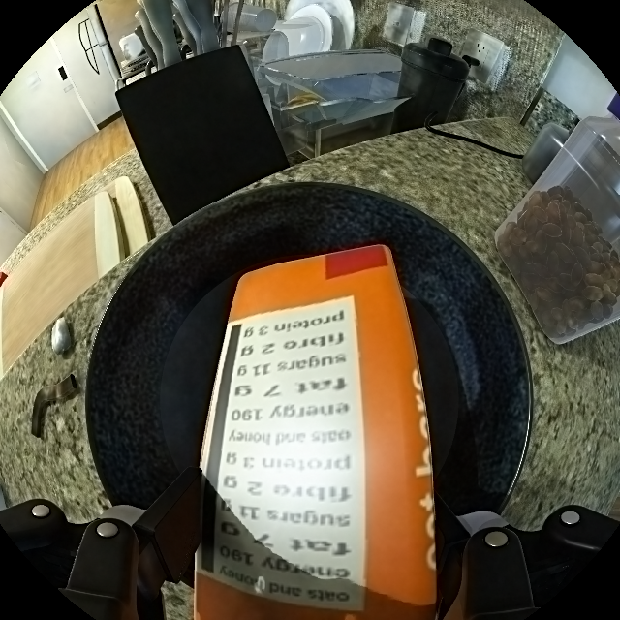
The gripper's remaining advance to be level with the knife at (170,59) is 3 centimetres.
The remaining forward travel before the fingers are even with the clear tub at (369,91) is 15 centimetres.
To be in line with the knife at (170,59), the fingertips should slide 14 centimetres to the left.
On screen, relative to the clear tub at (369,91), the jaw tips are lower.
